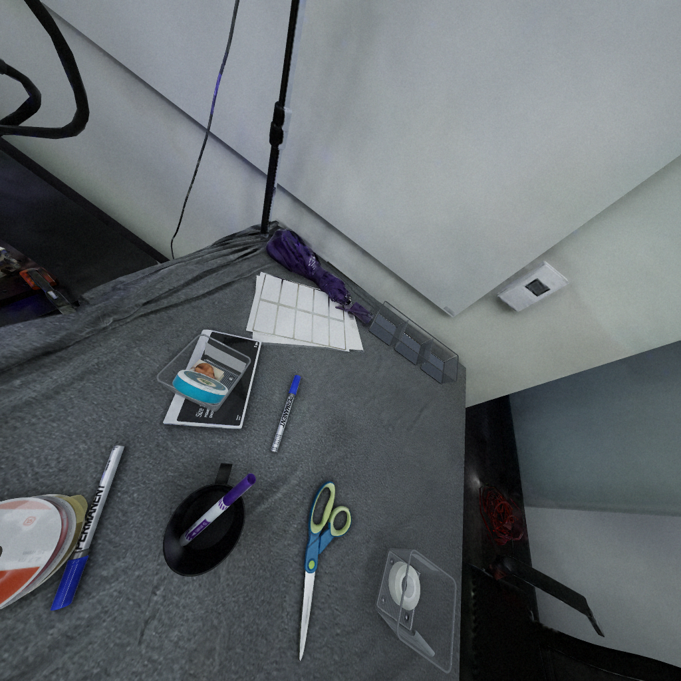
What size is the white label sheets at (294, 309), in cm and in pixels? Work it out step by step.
Physical size: about 28.2 cm
Opposite edges: (253, 301), (348, 320)
Size in pixels = sqrt((348 - 253)^2 + (320 - 301)^2) = 97 px
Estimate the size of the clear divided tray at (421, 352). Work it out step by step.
Physical size: about 33.3 cm
Opposite edges: (376, 315), (457, 374)
Size in pixels = sqrt((457 - 376)^2 + (374 - 315)^2) = 100 px
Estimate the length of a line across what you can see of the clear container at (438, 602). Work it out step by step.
Physical size: about 12.4 cm
Opposite edges: (375, 608), (454, 612)
Size in pixels = sqrt((454 - 375)^2 + (612 - 608)^2) = 79 px
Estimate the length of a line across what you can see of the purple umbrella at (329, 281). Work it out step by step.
Physical size: about 39.8 cm
Opposite edges: (272, 236), (374, 316)
Size in pixels = sqrt((374 - 272)^2 + (316 - 236)^2) = 130 px
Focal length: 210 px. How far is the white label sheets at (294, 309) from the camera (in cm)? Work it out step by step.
Distance = focal length * physical size / size in pixels = 210 * 28.2 / 97 = 61.1 cm
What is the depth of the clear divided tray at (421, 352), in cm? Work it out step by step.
Distance = focal length * physical size / size in pixels = 210 * 33.3 / 100 = 69.9 cm
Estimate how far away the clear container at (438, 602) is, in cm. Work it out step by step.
Distance = focal length * physical size / size in pixels = 210 * 12.4 / 79 = 33.0 cm
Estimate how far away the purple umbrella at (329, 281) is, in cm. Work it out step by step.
Distance = focal length * physical size / size in pixels = 210 * 39.8 / 130 = 64.3 cm
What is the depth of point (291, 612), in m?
0.317
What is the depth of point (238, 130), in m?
0.618
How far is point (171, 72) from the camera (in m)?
0.598
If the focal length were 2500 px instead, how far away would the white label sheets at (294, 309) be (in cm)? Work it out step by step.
Distance = focal length * physical size / size in pixels = 2500 * 28.2 / 97 = 726.8 cm
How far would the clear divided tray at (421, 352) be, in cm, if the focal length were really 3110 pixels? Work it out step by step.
Distance = focal length * physical size / size in pixels = 3110 * 33.3 / 100 = 1035.6 cm
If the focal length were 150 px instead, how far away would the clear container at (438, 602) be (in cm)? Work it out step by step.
Distance = focal length * physical size / size in pixels = 150 * 12.4 / 79 = 23.5 cm
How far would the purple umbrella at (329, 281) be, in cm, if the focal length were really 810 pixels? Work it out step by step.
Distance = focal length * physical size / size in pixels = 810 * 39.8 / 130 = 248.0 cm
